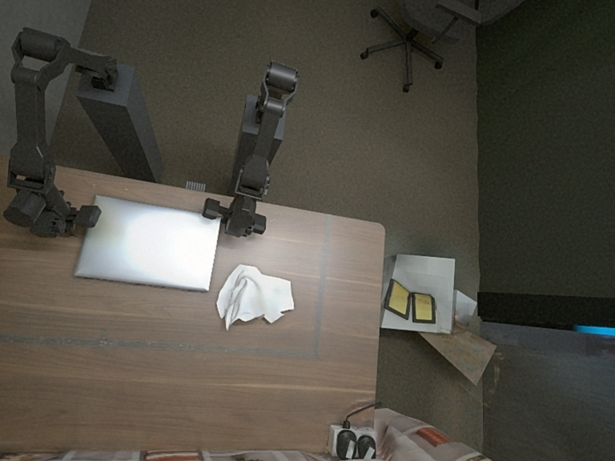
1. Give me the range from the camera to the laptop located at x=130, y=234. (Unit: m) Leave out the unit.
1.030
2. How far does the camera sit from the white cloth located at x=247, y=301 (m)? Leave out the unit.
1.032
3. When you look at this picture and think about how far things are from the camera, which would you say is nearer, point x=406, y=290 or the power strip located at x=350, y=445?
power strip located at x=350, y=445
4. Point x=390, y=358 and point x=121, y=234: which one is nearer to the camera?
point x=121, y=234
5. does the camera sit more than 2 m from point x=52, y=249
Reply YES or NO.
NO
